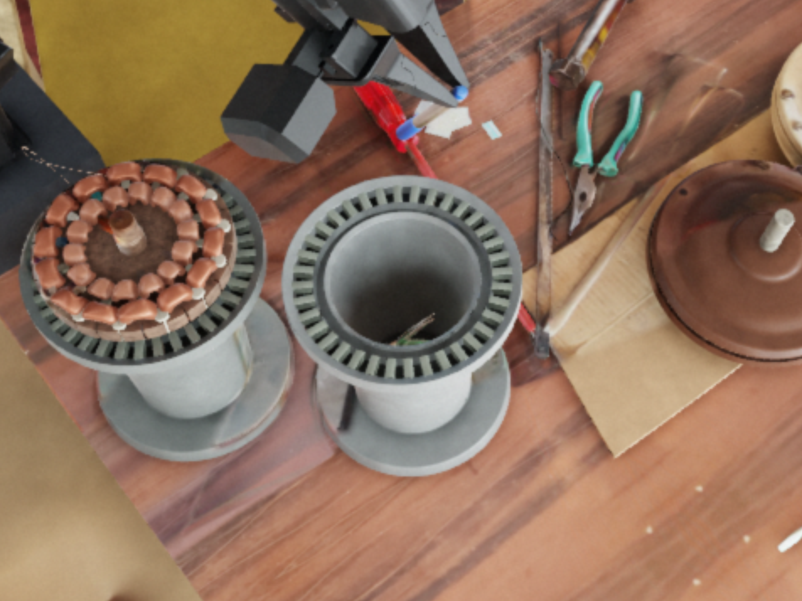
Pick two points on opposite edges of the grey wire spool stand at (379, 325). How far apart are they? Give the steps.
Real size ≈ 14.3 cm
Endpoints: (289, 325), (513, 325)
Size in the image = 513 - 289 = 224 px
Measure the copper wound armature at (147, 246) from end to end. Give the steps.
Real size ≈ 12.6 cm
Endpoints: (33, 282), (232, 220)
Size in the image = sqrt((232 - 33)^2 + (282 - 220)^2) = 208 px
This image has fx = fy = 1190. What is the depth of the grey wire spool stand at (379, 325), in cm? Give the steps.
Depth = focal length * real size / size in the image = 1190 * 14.3 / 224 = 76.0 cm
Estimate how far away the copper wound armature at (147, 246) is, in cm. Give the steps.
Depth = focal length * real size / size in the image = 1190 * 12.6 / 208 = 72.1 cm
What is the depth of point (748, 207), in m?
0.96
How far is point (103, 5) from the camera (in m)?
1.45
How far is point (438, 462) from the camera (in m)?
0.89
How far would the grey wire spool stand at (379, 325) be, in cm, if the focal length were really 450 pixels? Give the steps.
Depth = focal length * real size / size in the image = 450 * 14.3 / 224 = 28.7 cm
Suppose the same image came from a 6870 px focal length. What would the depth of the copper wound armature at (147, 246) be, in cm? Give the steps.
Depth = focal length * real size / size in the image = 6870 * 12.6 / 208 = 416.2 cm
